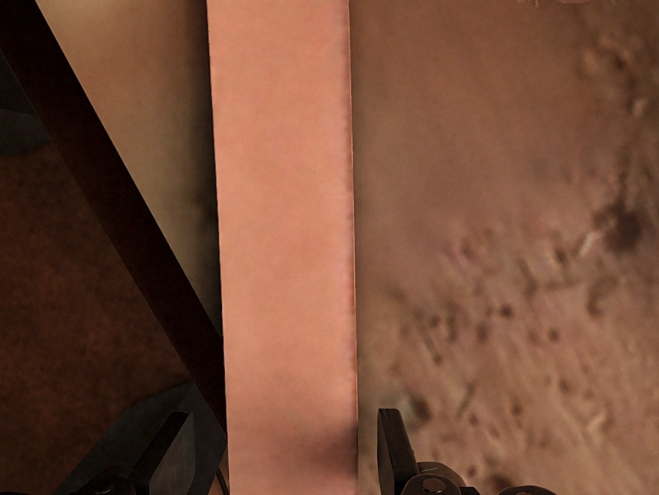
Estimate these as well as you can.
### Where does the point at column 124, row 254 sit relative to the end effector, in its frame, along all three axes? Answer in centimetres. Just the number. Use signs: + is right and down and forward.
(-6.6, -5.2, +4.0)

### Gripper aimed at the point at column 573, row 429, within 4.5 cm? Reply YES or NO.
NO

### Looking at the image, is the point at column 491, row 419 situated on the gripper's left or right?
right

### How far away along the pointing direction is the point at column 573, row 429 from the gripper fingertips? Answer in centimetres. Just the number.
0.5

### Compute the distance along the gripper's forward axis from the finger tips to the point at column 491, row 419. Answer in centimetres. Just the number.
0.5

